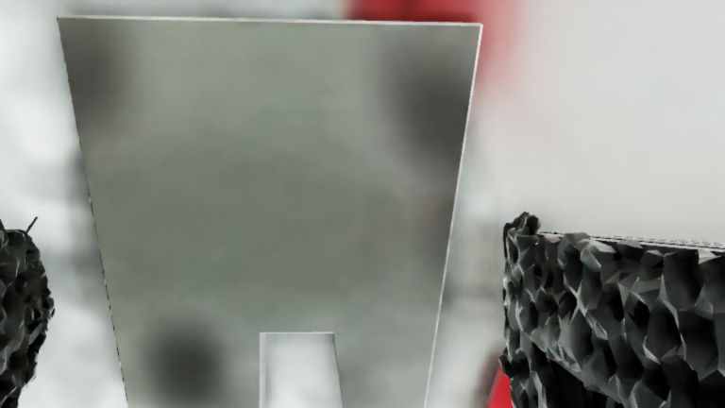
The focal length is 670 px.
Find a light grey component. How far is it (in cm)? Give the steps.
Pixel: (216, 171)
Edges: (91, 211), (454, 218)
Apparent span = √((454 − 91)² + (218 − 211)²) = 363 px
Real span ≈ 5.2 cm
Depth = focal length × real span ÷ apparent span = 670 × 5.2 ÷ 363 = 9.6 cm
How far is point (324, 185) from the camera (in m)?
0.092
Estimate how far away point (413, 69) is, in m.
0.086
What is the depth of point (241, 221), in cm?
9.4
